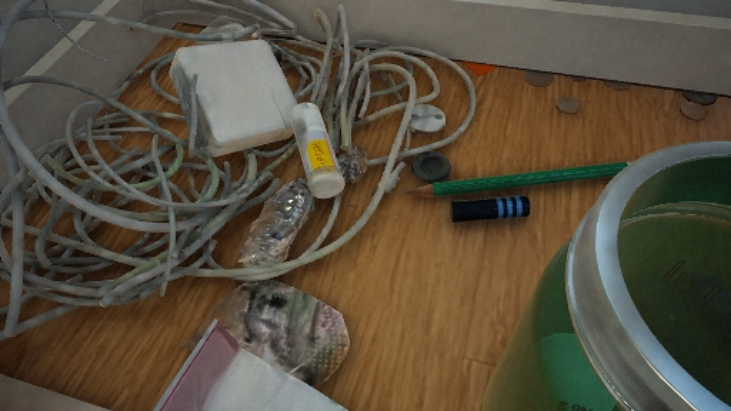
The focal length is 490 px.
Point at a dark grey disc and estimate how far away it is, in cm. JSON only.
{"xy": [434, 167], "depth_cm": 34.7}
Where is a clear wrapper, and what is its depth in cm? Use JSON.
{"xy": [266, 229], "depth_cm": 29.6}
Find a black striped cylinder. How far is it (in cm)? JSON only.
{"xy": [471, 211], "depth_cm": 31.1}
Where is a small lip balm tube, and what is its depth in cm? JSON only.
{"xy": [310, 133], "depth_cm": 32.7}
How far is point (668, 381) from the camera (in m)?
0.096
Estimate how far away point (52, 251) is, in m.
0.316
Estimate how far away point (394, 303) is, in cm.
29.0
